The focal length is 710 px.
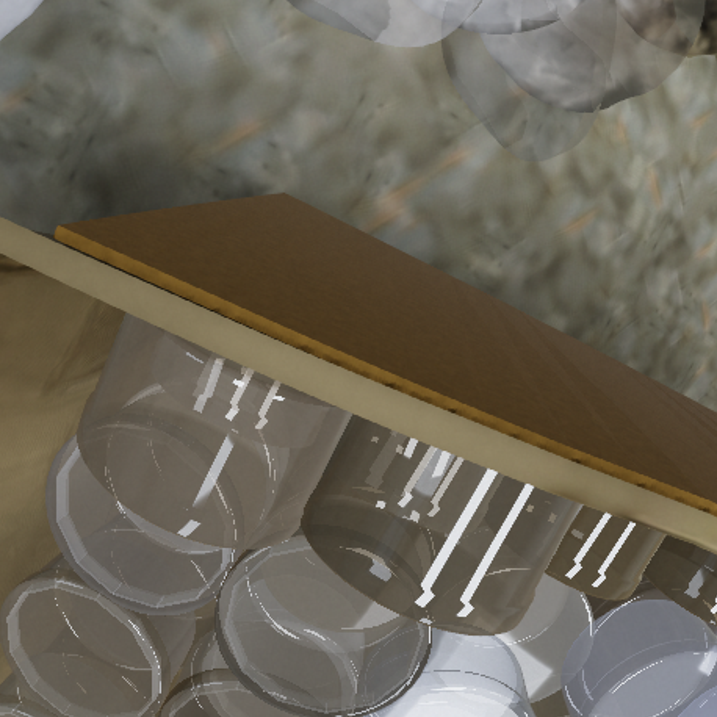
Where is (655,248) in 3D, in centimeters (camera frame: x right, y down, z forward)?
(23.9, -8.9, 53.7)

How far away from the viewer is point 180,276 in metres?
0.15

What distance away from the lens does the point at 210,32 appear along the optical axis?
0.35m

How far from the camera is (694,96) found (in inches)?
19.45

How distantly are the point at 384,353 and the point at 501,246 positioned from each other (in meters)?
0.34

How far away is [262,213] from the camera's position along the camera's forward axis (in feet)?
0.88

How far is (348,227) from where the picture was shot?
0.34 metres

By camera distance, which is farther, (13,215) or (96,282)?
(13,215)

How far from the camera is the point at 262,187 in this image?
1.316 ft

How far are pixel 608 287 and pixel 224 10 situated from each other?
35.1cm

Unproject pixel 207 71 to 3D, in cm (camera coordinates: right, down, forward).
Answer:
(-8.5, -15.5, 36.3)

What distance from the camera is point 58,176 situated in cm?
35.4

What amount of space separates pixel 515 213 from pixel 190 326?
374 millimetres

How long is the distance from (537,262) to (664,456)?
343 millimetres

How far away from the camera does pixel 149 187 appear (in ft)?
1.24

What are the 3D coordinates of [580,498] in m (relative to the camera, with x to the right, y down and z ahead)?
(0.046, 0.030, 0.143)

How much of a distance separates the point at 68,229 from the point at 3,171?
0.811 ft

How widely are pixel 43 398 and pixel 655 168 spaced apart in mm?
460

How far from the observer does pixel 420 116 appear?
42.0 centimetres
